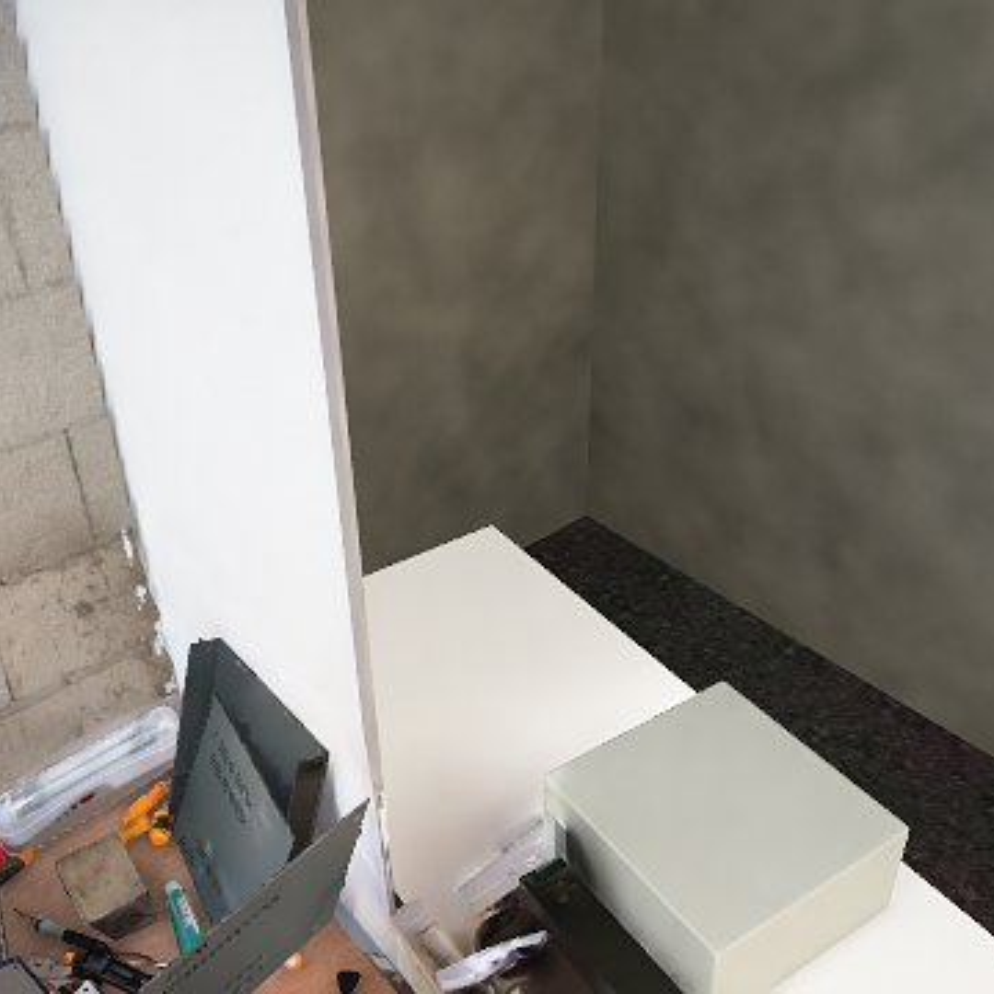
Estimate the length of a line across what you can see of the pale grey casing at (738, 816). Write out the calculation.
True size ≈ 33.0 cm
Edge pixels: (628, 930), (806, 748)
Apparent size = √((806 - 628)² + (930 - 748)²) = 255 px
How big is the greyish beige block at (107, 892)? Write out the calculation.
True size ≈ 13.3 cm
Edge pixels: (85, 847), (129, 936)
Apparent size = √((129 - 85)² + (936 - 847)²) = 99 px
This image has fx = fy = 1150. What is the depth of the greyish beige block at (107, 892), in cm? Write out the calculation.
Distance = focal length · true size / apparent size = 1150 · 13.3 / 99 = 154.5 cm
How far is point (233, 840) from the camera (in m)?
1.506
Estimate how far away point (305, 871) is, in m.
1.117
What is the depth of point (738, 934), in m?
1.266
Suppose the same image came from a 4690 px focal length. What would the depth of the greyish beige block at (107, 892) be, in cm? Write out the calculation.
Distance = focal length · true size / apparent size = 4690 · 13.3 / 99 = 630.1 cm
